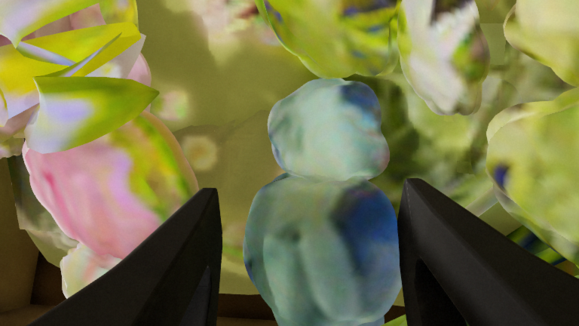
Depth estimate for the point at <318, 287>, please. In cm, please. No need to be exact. Around 9 centimetres
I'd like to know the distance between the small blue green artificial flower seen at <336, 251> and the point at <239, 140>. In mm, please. Around 45 millimetres
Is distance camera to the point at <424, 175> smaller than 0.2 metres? Yes
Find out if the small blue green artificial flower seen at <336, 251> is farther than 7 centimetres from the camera Yes
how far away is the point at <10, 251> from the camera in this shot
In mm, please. Around 180 millimetres
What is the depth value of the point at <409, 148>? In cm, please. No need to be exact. Around 12 centimetres
